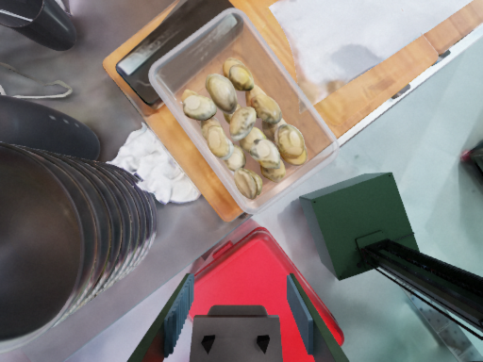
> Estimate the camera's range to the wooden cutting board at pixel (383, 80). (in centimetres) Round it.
around 27 cm
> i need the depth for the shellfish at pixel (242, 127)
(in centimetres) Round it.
around 24 cm
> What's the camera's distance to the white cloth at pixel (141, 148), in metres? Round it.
around 0.30 m
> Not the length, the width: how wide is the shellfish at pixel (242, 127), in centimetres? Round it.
around 4 cm
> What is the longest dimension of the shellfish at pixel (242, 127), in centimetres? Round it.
around 6 cm
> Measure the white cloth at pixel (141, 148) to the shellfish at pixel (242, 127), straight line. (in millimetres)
around 210 mm
